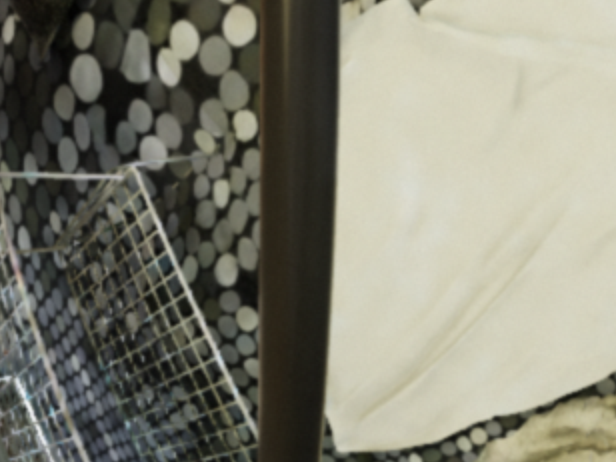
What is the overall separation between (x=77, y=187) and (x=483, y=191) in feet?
2.472

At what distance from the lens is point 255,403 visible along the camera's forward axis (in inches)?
32.54

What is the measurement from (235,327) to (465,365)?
1.079ft

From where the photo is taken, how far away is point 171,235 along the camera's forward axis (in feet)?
2.986

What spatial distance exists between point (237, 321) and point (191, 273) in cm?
10.6

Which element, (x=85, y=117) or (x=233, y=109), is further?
(x=85, y=117)

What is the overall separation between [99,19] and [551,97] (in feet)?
2.444

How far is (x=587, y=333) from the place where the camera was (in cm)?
52.7

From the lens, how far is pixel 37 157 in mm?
1120

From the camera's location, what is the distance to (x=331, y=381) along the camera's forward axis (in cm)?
72.7

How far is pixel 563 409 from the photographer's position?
21.55 inches

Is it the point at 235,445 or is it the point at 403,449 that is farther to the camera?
the point at 235,445

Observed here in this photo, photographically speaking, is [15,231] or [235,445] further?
[15,231]

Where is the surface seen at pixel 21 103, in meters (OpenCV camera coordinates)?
(-0.607, -0.260, 1.129)

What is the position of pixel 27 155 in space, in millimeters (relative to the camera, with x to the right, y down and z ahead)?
(-594, -149, 1148)

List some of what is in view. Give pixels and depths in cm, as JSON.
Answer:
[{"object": "wire shelf rack", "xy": [63, 239], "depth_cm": 79.0}]

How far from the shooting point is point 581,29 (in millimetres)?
487

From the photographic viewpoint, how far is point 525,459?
0.560 metres
